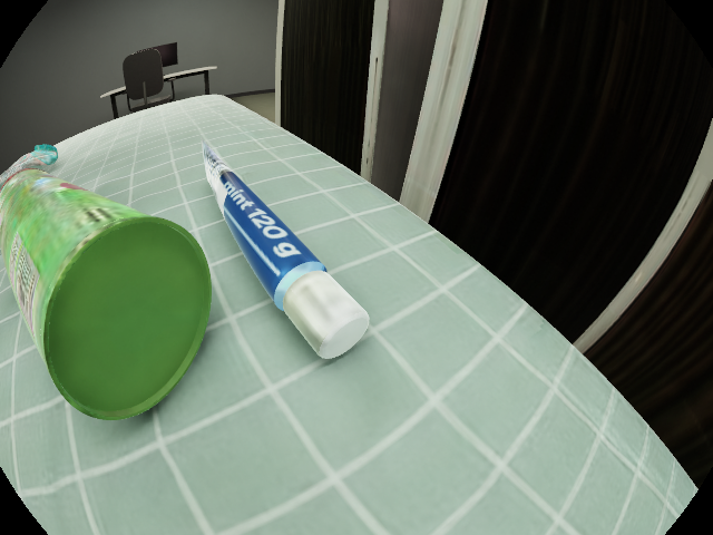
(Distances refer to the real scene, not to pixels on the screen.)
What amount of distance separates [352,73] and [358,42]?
0.109m

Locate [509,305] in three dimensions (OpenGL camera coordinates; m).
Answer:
(0.086, -0.021, -0.140)

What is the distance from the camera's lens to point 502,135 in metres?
0.307

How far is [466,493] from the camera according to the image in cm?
7.0

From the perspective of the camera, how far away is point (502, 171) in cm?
33.9

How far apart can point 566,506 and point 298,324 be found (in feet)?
0.437

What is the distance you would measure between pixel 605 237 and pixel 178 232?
1.942 ft

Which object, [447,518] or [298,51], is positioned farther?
[298,51]

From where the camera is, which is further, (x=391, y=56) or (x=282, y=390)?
(x=391, y=56)

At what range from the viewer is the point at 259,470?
72 mm

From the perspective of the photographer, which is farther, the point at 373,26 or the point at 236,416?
the point at 373,26

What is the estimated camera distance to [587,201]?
337mm

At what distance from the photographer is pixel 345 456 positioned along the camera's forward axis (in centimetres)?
7.9

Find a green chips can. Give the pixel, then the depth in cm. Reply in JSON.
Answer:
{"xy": [98, 339], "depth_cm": 5.2}

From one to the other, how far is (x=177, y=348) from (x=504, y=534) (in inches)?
5.40

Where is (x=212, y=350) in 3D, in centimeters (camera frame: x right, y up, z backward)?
(-5.9, -3.4, -10.1)

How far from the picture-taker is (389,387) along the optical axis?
0.327 ft

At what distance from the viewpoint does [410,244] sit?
6.66 inches
